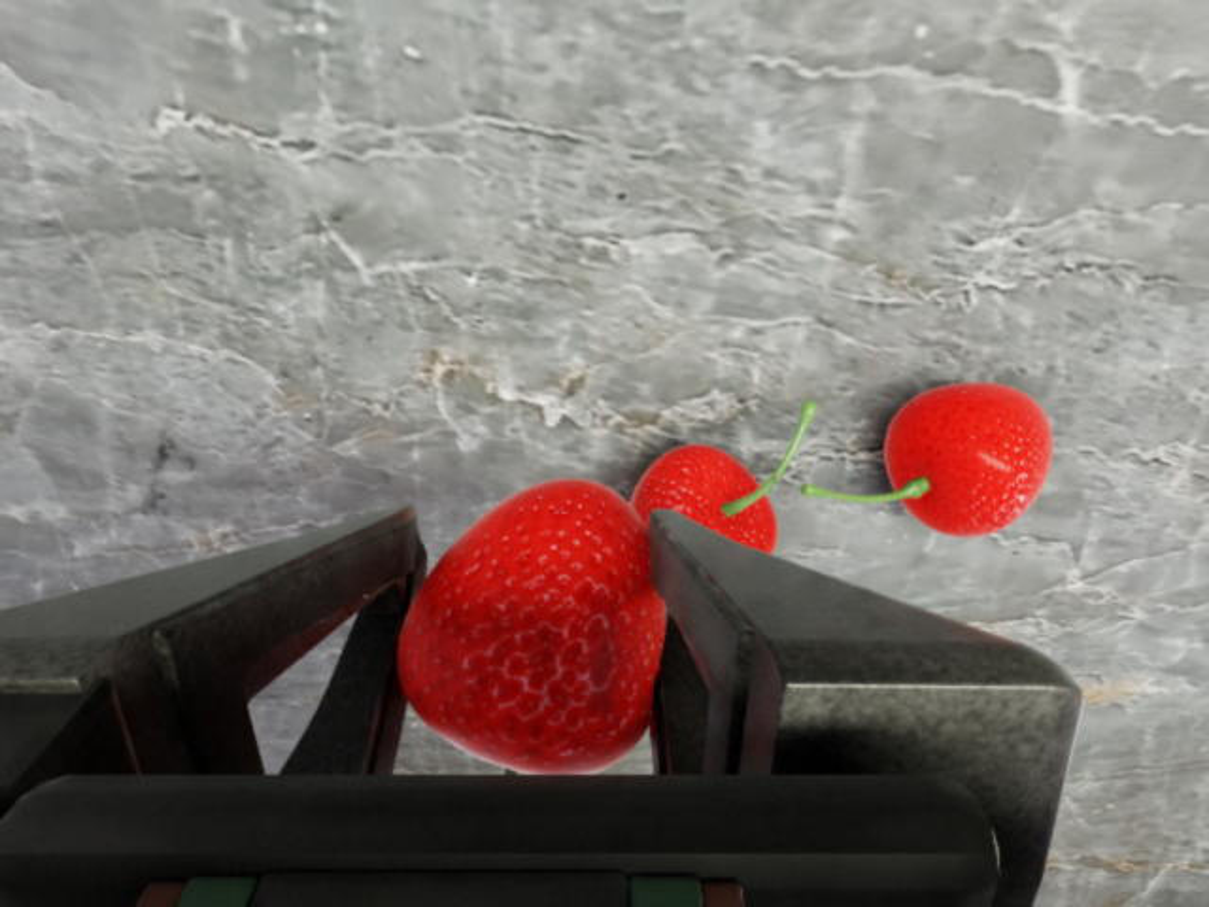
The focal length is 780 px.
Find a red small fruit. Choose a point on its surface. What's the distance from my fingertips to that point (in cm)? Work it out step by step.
Where the fingertips would meet: at (539, 556), depth ≈ 12.8 cm
Red small fruit: at (531, 683), depth ≈ 9.9 cm
Ahead = object depth - fingertip depth = 9.9 - 12.8 = -2.9 cm
Right of the fingertips ≈ 0.1 cm
Down from the fingertips ≈ 1.2 cm
Distance = sqrt(ahead^2 + right^2 + down^2) = sqrt((-2.9)^2 + 0.1^2 + 1.2^2) = 3.1 cm
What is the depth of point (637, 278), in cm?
19.1
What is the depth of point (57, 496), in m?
0.225
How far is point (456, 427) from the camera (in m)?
0.213
